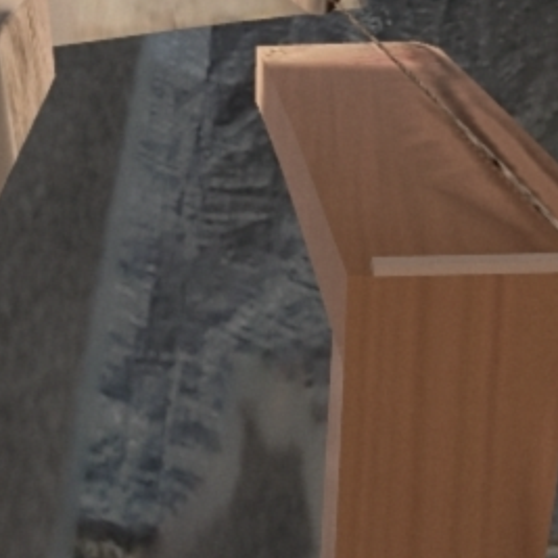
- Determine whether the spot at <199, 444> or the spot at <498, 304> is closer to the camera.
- the spot at <498, 304>
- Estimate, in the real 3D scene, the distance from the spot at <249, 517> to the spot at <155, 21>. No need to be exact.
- approx. 85 centimeters
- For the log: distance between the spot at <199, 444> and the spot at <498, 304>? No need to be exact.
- approx. 88 centimeters
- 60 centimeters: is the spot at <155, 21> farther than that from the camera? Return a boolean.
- false
